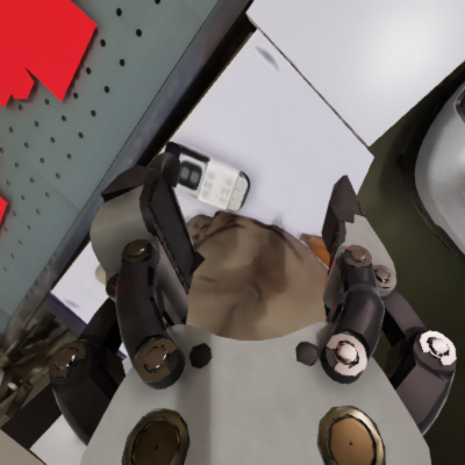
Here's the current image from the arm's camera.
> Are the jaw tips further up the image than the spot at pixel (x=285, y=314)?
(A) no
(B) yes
B
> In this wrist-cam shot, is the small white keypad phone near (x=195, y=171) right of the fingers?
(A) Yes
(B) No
B
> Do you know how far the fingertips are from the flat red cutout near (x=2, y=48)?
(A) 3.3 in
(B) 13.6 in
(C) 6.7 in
B
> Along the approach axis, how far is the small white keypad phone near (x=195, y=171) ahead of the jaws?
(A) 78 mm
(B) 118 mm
B
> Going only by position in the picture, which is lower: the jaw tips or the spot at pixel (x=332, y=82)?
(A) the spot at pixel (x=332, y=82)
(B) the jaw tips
B
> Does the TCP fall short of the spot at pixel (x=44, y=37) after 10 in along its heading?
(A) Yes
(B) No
B
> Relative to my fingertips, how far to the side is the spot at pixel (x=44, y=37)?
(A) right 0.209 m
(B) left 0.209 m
B
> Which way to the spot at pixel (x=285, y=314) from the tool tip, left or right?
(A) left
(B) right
B
